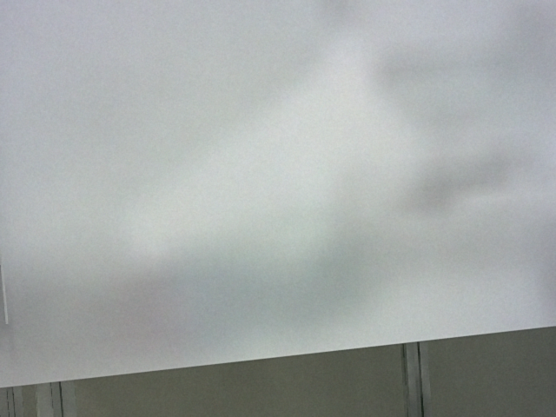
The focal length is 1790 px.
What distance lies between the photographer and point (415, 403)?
10.315 feet

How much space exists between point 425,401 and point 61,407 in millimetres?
1338

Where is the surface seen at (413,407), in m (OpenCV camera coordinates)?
(0.239, 0.351, 3.144)

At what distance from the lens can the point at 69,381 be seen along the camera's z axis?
1.898 metres

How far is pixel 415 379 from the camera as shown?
3142 mm

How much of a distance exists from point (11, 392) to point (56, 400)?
112.5 cm

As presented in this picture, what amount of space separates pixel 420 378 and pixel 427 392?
0.028 m

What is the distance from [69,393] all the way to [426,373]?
1.339 meters

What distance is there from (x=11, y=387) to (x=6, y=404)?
0.030 m

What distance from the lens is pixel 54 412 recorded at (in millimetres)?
1909

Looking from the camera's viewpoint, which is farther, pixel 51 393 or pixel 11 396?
pixel 11 396

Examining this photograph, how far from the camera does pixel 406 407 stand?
3169mm

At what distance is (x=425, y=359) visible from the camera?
314.2cm

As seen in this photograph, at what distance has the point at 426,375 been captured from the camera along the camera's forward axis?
314.5 cm

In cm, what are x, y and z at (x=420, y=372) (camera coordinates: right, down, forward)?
(25.1, 28.9, 315.3)

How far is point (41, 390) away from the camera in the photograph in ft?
6.208

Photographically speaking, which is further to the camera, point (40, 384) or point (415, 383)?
point (415, 383)

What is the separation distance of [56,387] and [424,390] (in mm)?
1340

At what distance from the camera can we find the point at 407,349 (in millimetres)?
3134

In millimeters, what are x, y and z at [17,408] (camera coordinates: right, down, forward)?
(-437, 336, 3001)

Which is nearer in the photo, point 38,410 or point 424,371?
point 38,410
